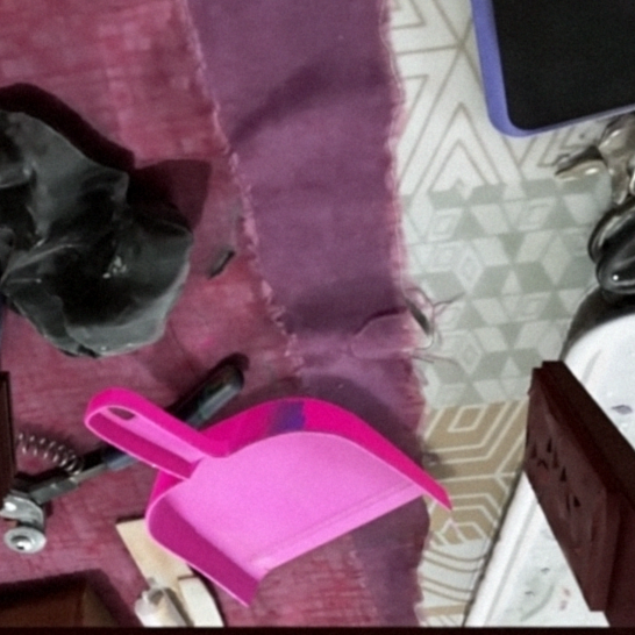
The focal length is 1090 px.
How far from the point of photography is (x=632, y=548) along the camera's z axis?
153 millimetres

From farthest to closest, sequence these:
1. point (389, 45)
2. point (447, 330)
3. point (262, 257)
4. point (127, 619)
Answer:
1. point (127, 619)
2. point (447, 330)
3. point (262, 257)
4. point (389, 45)

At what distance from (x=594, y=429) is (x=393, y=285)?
31.2cm

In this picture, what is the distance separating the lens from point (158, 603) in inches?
24.12

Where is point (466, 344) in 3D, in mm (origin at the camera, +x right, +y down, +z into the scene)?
(69, 13, 512)

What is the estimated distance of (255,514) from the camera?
1.918ft

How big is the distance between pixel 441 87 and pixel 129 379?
0.674ft

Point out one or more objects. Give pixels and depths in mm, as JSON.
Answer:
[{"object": "blue-handled wheeled nippers", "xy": [29, 526], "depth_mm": 566}, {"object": "black folded sunglasses", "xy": [627, 277], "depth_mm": 469}, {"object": "pink dustpan", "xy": [265, 466], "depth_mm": 559}, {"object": "metal trinkets", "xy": [616, 143], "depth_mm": 436}, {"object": "black rubber glove", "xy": [56, 194], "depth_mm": 412}]

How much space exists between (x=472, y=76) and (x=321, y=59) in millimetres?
59

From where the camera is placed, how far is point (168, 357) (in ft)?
1.661

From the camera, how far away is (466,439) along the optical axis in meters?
0.557

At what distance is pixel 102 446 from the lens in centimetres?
54.6

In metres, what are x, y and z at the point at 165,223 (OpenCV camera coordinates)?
(-0.060, -0.037, 0.422)

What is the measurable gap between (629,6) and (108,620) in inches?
17.69

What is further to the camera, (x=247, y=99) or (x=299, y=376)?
(x=299, y=376)

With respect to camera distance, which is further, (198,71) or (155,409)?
(155,409)

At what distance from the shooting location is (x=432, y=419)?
54.5cm

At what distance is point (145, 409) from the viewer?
18.74 inches
